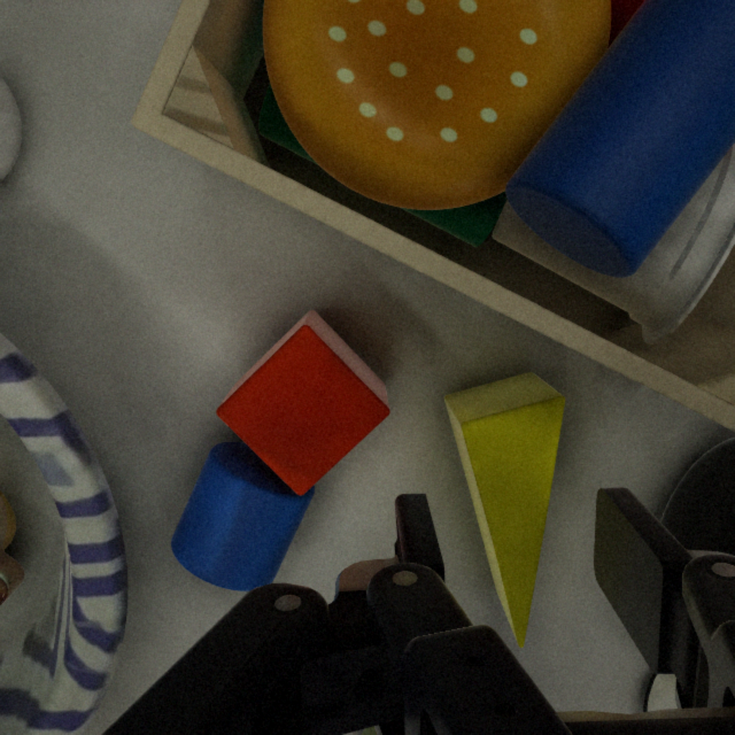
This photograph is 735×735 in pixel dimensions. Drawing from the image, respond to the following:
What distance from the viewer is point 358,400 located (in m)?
0.170

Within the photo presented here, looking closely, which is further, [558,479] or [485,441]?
[558,479]

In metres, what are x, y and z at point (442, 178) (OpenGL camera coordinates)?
(0.015, 0.037, -0.145)

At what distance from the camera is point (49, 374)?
199mm

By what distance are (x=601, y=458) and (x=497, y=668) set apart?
0.422ft

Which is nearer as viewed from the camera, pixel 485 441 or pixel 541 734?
pixel 541 734

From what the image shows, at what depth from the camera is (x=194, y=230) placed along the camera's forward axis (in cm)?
19.2

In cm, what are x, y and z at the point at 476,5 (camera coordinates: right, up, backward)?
(1.9, 6.4, -13.1)

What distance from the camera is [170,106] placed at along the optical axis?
12.6 cm

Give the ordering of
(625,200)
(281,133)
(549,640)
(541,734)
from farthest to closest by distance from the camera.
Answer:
(549,640) > (281,133) > (625,200) > (541,734)

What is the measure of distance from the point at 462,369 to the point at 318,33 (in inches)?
3.77

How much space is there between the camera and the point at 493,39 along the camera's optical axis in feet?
0.434

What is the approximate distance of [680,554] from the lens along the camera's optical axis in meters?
0.129

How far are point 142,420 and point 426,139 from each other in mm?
111

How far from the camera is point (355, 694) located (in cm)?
11.2

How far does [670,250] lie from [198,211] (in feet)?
0.374

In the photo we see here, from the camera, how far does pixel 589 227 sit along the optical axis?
0.414 feet
